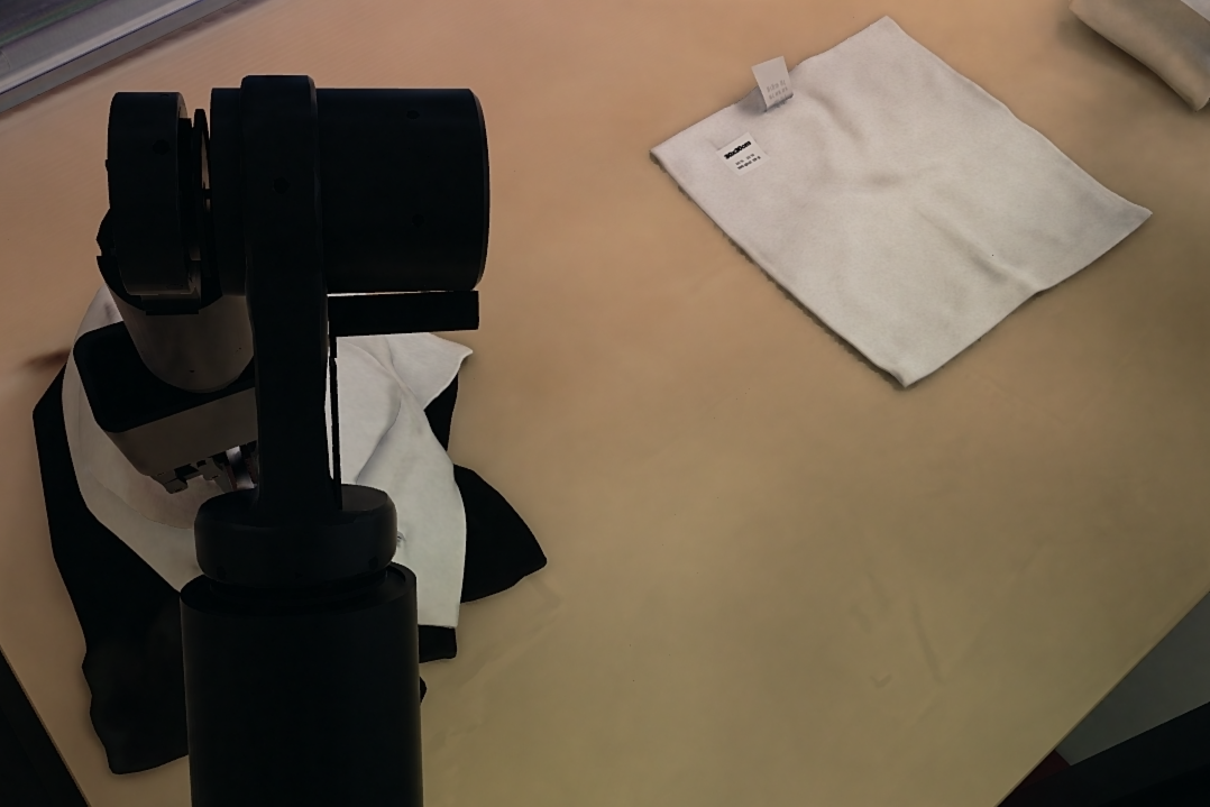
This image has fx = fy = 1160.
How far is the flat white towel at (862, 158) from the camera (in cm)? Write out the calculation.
True size: about 30.6 cm
Endpoints: (756, 65), (1025, 300)
Apparent size = sqrt((1025 - 756)^2 + (300 - 65)^2) = 357 px
Distance from the camera = focal length * true size / apparent size = 1160 * 30.6 / 357 = 99.4 cm
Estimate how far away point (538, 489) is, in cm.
85.1
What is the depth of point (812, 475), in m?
0.866
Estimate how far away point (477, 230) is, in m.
0.323
